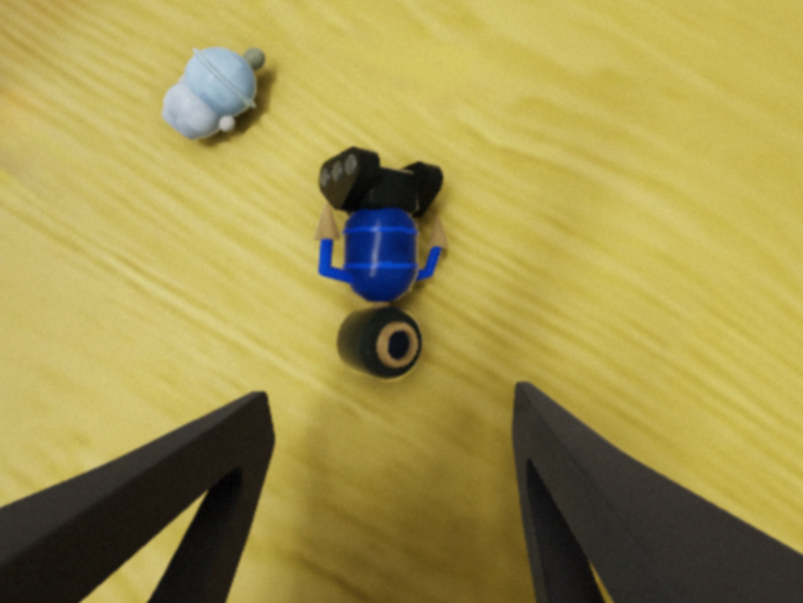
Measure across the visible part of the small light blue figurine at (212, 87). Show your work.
True size ~ 2.8 cm
Edge pixels: (201, 138), (221, 48)
Size in the image = sqrt((221 - 201)**2 + (138 - 48)**2) = 92 px
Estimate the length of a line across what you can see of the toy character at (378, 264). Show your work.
True size ~ 5.6 cm
Edge pixels: (369, 376), (386, 166)
Size in the image = sqrt((386 - 369)**2 + (376 - 166)**2) = 211 px
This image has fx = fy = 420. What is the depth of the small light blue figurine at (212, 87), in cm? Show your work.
Depth = focal length * true size / size in the image = 420 * 2.8 / 92 = 12.8 cm
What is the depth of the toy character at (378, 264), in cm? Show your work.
Depth = focal length * true size / size in the image = 420 * 5.6 / 211 = 11.1 cm
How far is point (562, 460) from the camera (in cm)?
5.6
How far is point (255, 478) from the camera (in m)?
0.083
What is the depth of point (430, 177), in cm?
12.0
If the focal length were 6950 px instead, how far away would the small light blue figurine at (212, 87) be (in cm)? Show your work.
Depth = focal length * true size / size in the image = 6950 * 2.8 / 92 = 211.5 cm
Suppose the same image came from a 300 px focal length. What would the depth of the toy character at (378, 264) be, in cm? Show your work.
Depth = focal length * true size / size in the image = 300 * 5.6 / 211 = 8.0 cm
